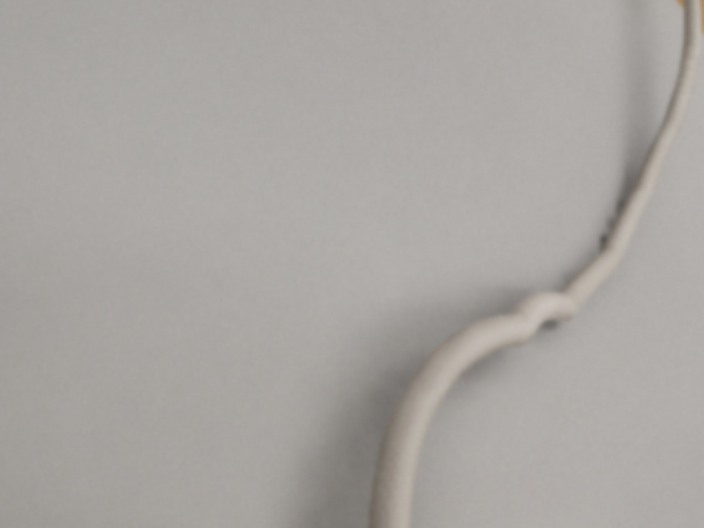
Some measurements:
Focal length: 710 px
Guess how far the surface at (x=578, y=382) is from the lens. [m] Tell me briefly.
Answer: Somewhere near 0.184 metres.
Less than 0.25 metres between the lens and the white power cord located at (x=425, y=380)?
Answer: Yes.
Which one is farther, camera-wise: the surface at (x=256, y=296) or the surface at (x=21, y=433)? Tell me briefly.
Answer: Probably the surface at (x=256, y=296).
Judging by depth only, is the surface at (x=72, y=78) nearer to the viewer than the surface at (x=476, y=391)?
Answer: Yes.
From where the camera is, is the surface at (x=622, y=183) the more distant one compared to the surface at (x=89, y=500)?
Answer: Yes.
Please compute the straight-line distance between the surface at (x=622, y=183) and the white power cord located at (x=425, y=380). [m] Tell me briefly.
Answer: 0.141 metres or so.
